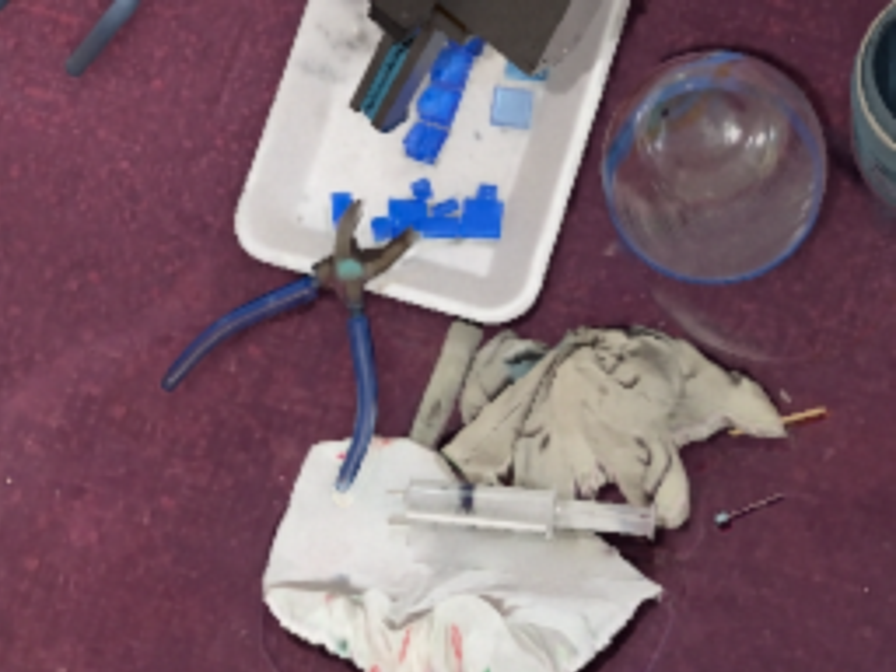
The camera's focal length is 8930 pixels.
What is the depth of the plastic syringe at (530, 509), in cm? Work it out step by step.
Physical span ≈ 13.1 cm
Edges: (397, 490), (653, 527)
Apparent span = √((653 − 397)² + (527 − 490)²) = 259 px
Distance from the camera = focal length × physical span / apparent span = 8930 × 13.1 / 259 = 451.7 cm
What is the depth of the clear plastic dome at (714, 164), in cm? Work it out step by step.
Physical span ≈ 11.7 cm
Edges: (714, 53), (714, 283)
Apparent span = 283 − 53 = 230 px
Distance from the camera = focal length × physical span / apparent span = 8930 × 11.7 / 230 = 454.3 cm
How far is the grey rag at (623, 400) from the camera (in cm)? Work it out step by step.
Physical span ≈ 8.5 cm
Edges: (604, 482), (641, 325)
Apparent span = √((641 − 604)² + (482 − 325)²) = 161 px
Distance from the camera = focal length × physical span / apparent span = 8930 × 8.5 / 161 = 471.5 cm
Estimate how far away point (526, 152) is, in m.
4.56
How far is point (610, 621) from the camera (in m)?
4.46
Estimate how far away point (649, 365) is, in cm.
449.5
